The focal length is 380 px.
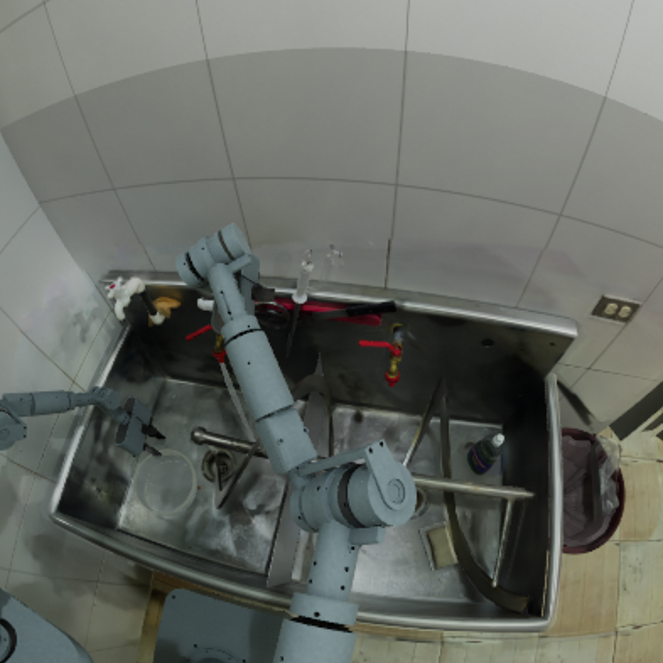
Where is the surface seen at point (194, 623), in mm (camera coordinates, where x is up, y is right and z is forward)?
(-1007, -504, 991)

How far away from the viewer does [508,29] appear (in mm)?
367

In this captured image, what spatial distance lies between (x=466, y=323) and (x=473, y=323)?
0.051 feet

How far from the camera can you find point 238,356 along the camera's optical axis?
1.408 feet

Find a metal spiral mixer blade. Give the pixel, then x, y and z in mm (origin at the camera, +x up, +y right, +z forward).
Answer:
(491, 586), at (-637, 406, 743)

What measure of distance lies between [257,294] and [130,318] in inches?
24.86

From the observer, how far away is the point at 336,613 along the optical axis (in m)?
0.269

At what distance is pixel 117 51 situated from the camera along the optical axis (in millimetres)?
461

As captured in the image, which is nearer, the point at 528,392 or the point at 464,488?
the point at 464,488

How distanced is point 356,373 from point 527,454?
54.6 cm

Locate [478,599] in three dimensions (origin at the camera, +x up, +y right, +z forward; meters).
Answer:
(-0.772, 0.427, 0.846)

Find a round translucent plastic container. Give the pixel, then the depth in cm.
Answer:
[167, 481], 111.6 cm

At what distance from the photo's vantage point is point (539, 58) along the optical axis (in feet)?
1.266

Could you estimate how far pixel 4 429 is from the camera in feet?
1.590

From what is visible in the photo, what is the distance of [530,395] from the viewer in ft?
3.253

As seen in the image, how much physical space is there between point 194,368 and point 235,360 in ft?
2.934

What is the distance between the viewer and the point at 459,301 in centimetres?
82.3

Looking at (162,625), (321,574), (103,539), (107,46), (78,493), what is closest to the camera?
(321,574)

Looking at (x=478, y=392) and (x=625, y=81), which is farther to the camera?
(x=478, y=392)
